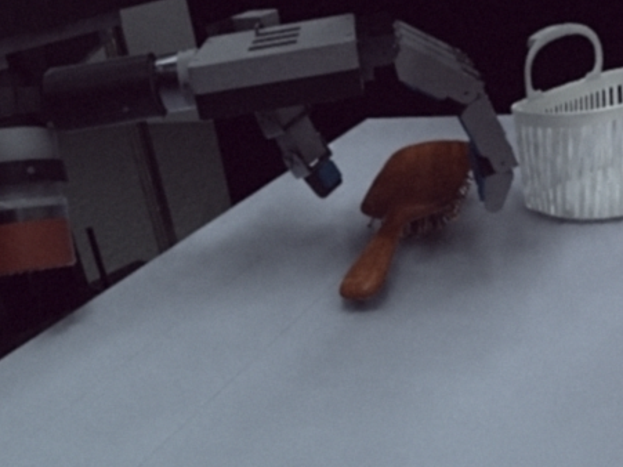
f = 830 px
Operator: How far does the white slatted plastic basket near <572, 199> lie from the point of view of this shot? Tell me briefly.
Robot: Around 0.644m.
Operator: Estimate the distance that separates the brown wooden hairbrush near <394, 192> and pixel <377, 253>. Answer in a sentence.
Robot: I'd say 0.093m.
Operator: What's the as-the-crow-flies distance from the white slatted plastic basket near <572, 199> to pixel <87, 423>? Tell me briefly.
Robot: roughly 0.395m
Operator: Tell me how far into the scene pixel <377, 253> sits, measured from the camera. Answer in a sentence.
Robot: I'd estimate 0.598m.
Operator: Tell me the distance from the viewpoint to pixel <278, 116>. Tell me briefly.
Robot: Close to 0.676m.
